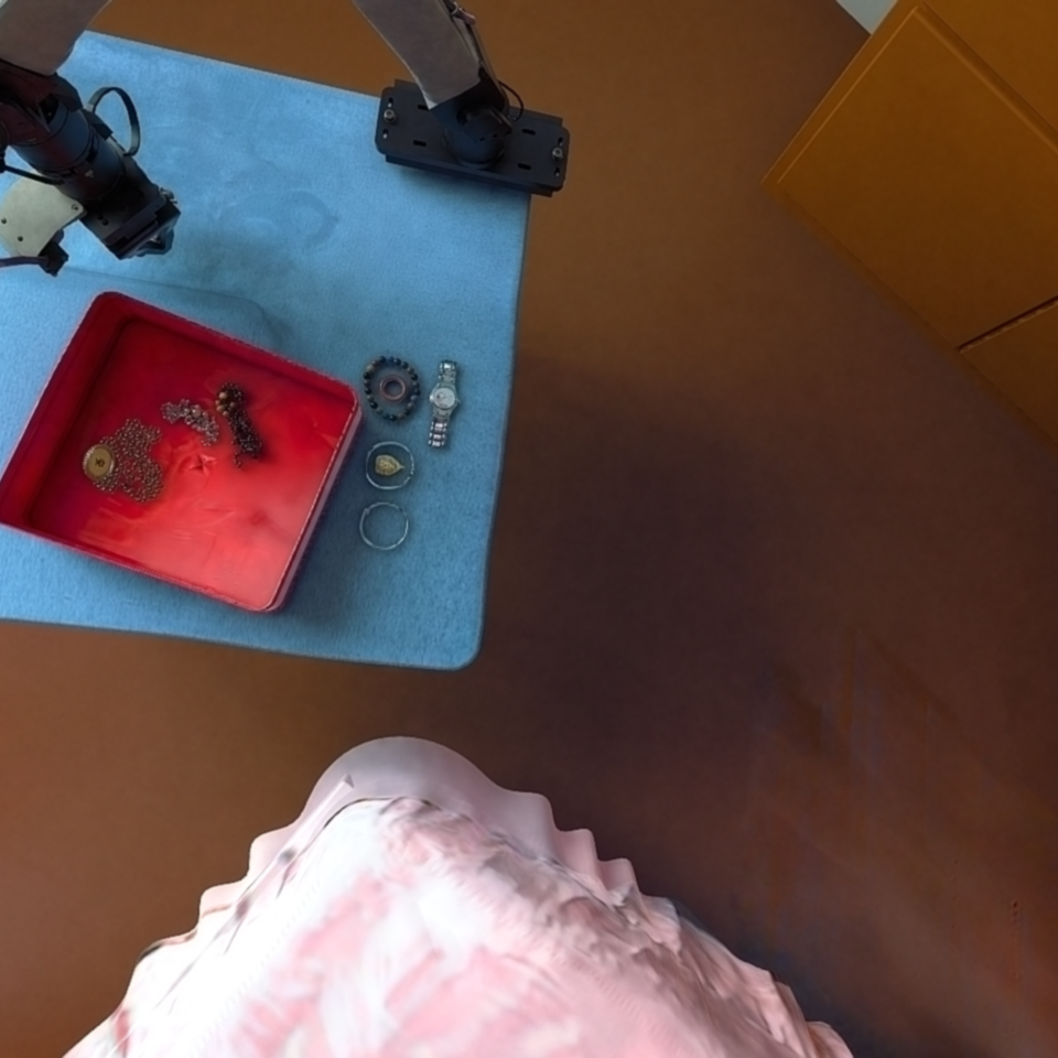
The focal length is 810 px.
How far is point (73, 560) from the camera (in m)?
0.774
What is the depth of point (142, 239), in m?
0.707
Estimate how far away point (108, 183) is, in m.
0.665
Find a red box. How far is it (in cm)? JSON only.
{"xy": [279, 503], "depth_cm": 81.8}
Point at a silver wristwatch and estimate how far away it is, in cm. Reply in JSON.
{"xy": [447, 396], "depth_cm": 86.0}
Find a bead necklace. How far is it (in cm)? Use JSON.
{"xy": [93, 462], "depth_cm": 77.1}
